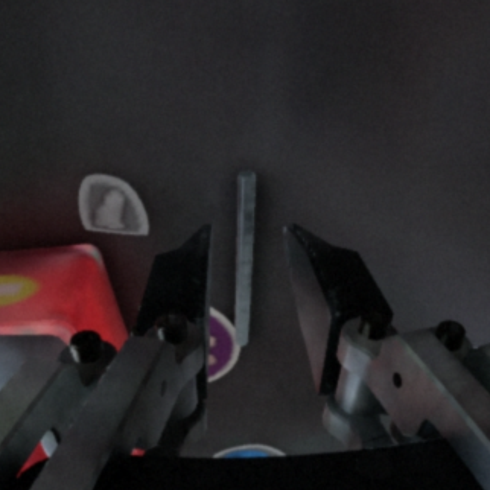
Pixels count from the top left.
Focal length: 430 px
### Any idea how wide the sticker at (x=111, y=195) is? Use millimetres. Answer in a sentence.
A grasp on the sticker at (x=111, y=195) requires a jaw opening of about 26 mm.

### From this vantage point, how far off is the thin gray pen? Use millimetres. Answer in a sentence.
The thin gray pen has a depth from the camera of 167 mm.

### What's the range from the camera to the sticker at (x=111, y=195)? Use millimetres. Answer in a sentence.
From the viewpoint of this photo, the sticker at (x=111, y=195) is 165 mm away.

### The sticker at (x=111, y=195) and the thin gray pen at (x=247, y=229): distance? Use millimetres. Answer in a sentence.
The actual distance between the sticker at (x=111, y=195) and the thin gray pen at (x=247, y=229) is close to 55 mm.

